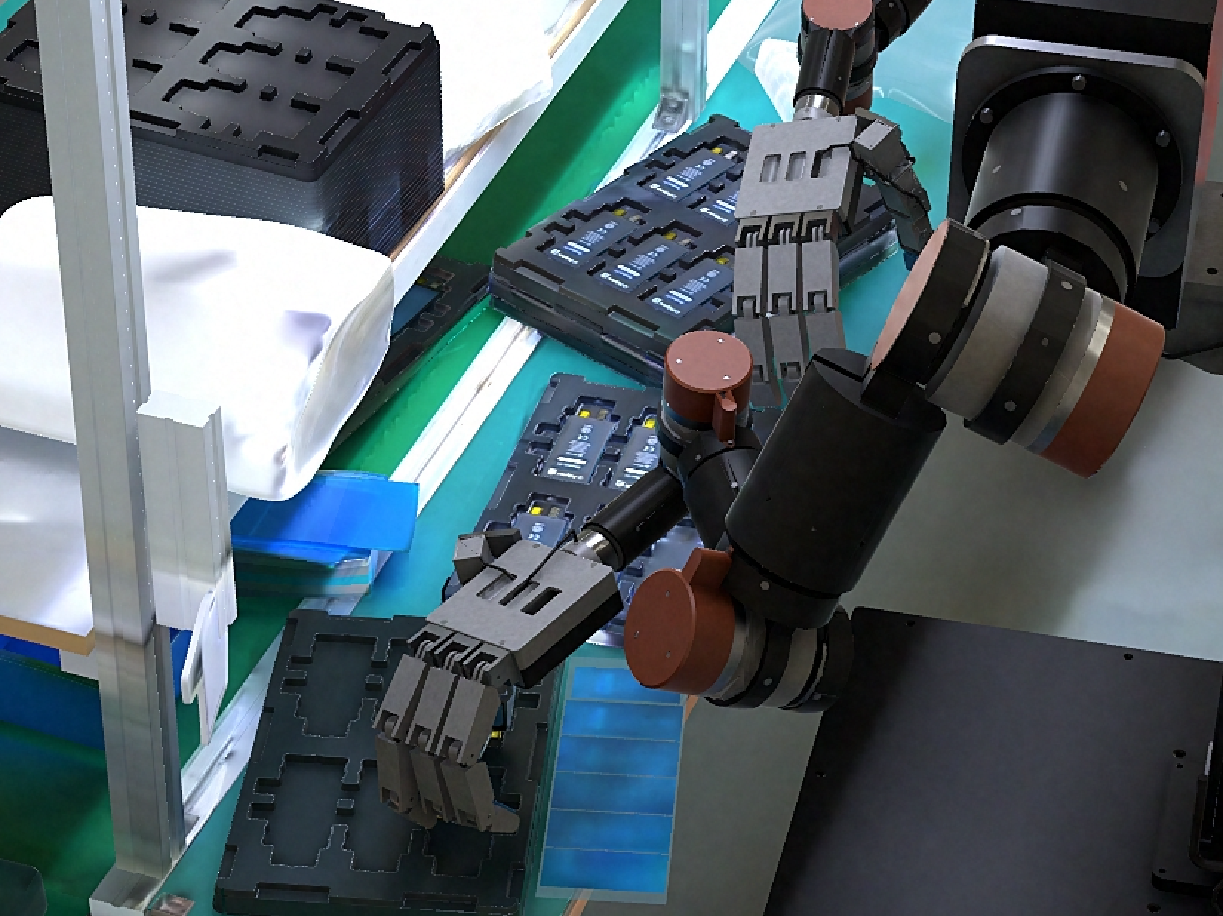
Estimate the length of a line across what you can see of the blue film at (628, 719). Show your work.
Physical span ≈ 9.6 cm
Endpoints: (563, 716), (681, 723)
Span in the image = √((681 − 563)² + (723 − 716)²) = 118 px
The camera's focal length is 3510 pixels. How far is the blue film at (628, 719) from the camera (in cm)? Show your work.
Depth = focal length × physical span / span in the image = 3510 × 9.6 / 118 = 285.6 cm
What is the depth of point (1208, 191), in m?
2.962
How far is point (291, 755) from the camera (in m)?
2.772
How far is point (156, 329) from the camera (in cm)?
269.8
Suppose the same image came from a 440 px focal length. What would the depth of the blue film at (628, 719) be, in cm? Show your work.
Depth = focal length × physical span / span in the image = 440 × 9.6 / 118 = 35.8 cm
